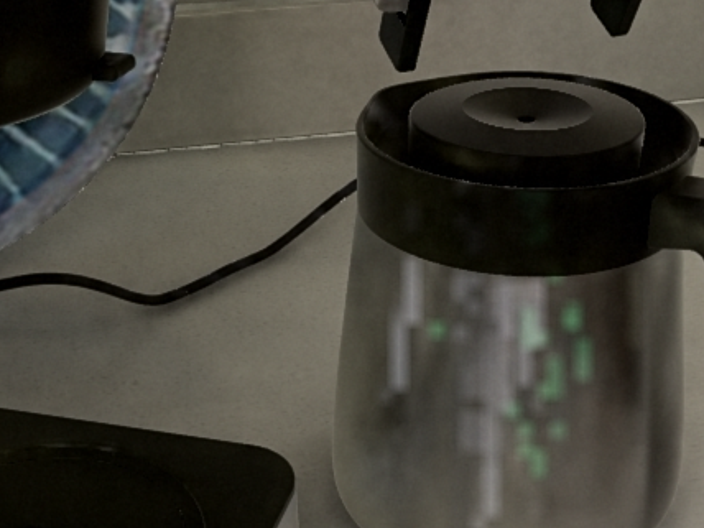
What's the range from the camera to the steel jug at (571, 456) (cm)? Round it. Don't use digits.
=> forty-five centimetres
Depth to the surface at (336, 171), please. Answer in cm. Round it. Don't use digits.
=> eighty-eight centimetres
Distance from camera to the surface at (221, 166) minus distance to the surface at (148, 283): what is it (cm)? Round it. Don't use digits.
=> sixteen centimetres
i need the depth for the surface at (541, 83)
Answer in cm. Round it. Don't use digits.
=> fifty centimetres
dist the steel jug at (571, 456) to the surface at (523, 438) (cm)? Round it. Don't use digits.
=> two centimetres
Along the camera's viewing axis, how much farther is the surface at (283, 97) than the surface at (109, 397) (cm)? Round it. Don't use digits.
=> thirty centimetres
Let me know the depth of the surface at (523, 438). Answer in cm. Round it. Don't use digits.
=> forty-five centimetres
